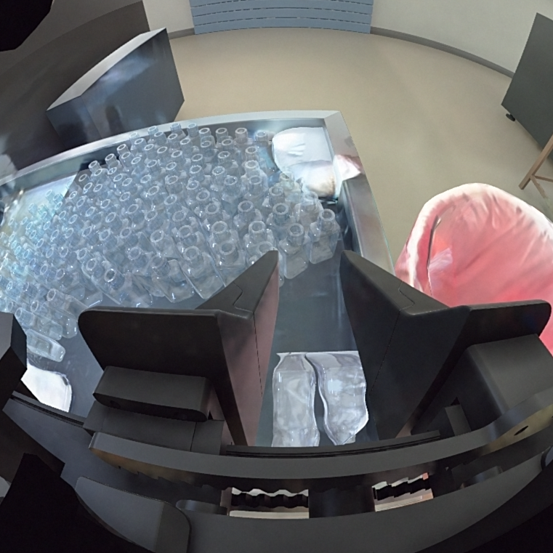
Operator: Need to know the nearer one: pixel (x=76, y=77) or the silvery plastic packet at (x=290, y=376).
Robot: silvery plastic packet at (x=290, y=376)
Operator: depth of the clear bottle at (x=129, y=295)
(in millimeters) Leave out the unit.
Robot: 289
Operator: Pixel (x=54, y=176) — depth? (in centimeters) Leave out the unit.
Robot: 49.0
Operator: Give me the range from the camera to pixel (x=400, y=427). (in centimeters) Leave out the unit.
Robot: 5.9
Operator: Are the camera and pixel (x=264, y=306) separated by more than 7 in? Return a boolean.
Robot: false
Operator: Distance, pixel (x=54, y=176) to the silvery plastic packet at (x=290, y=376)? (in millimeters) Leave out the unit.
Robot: 701
